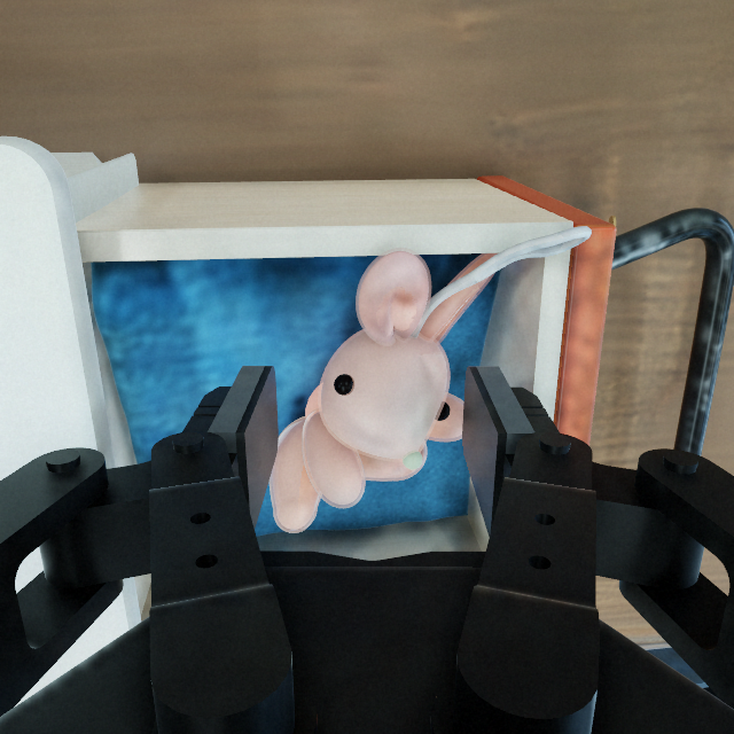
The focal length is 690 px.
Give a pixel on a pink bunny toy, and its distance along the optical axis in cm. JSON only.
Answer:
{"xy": [358, 405], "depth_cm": 15.5}

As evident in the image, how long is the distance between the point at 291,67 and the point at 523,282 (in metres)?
0.103

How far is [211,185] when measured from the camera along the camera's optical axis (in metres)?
0.210

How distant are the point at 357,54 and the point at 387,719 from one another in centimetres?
19.3

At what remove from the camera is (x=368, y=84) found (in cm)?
21.2

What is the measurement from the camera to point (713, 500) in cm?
9.8

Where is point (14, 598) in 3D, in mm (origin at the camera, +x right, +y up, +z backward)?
(-47, -31, -92)

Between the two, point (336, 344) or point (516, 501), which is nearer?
point (516, 501)

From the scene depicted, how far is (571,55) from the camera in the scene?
0.705 ft

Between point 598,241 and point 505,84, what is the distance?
0.093 m

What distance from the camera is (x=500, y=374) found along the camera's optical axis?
0.147 meters

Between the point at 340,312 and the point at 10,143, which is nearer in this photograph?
the point at 10,143

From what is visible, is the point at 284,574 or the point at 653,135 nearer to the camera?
the point at 284,574

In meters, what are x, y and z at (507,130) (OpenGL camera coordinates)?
(0.045, 0.076, -0.221)

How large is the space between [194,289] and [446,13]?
4.62 inches

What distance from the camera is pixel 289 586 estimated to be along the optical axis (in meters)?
0.082

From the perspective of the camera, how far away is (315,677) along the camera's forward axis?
0.227ft

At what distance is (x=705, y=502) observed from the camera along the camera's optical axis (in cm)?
9.8
